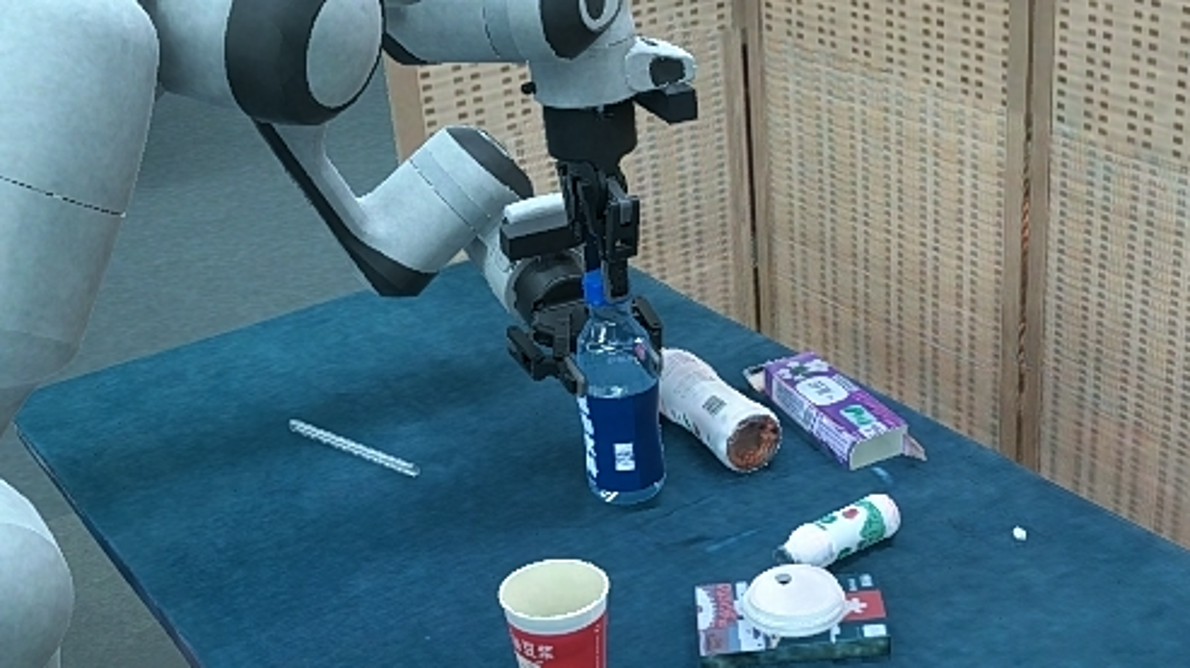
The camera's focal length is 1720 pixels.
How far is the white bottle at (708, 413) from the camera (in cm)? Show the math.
Physical span: about 5.6 cm
Endpoints: (694, 433), (729, 386)
Span in the image = sqrt((729 - 694)^2 + (433 - 386)^2) = 59 px
Distance = focal length * physical span / span in the image = 1720 * 5.6 / 59 = 163.3 cm
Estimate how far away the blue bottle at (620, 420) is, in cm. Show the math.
Physical span: about 18.3 cm
Endpoints: (611, 306), (627, 503)
Span in the image = sqrt((627 - 611)^2 + (503 - 306)^2) = 198 px
Distance = focal length * physical span / span in the image = 1720 * 18.3 / 198 = 159.0 cm
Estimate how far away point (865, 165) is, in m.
2.161
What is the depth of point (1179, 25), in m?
1.685
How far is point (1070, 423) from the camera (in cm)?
201.1
